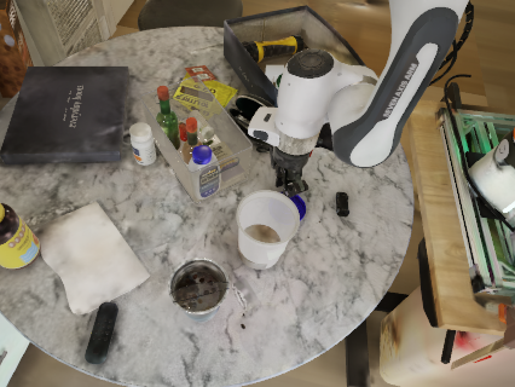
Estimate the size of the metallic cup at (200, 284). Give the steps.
Physical size ≈ 10.0 cm
Edge pixels: (179, 309), (219, 263)
Size in the image = √((219 - 179)² + (309 - 263)²) = 61 px
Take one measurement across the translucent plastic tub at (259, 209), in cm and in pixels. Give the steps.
Physical size ≈ 11.1 cm
Edge pixels: (238, 229), (297, 229)
Size in the image = 297 - 238 = 59 px
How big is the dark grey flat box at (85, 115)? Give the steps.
Physical size ≈ 26.7 cm
Edge pixels: (12, 115), (125, 115)
Size in the image = 125 - 12 = 113 px
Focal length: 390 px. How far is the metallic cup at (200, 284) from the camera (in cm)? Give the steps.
Distance from the camera = focal length × physical size / size in the image = 390 × 10.0 / 61 = 63.9 cm
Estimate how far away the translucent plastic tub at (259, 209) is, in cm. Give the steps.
Distance from the camera = focal length × physical size / size in the image = 390 × 11.1 / 59 = 73.4 cm
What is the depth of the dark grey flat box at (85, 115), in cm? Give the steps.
Distance from the camera = focal length × physical size / size in the image = 390 × 26.7 / 113 = 92.2 cm
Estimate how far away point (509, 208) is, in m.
0.770
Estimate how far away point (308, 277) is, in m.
0.791
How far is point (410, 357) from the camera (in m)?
1.136
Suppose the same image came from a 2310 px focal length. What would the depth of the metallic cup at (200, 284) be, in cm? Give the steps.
Distance from the camera = focal length × physical size / size in the image = 2310 × 10.0 / 61 = 378.7 cm
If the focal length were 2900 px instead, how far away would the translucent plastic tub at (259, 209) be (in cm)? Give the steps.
Distance from the camera = focal length × physical size / size in the image = 2900 × 11.1 / 59 = 545.6 cm
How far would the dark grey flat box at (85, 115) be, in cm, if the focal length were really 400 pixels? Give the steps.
Distance from the camera = focal length × physical size / size in the image = 400 × 26.7 / 113 = 94.5 cm
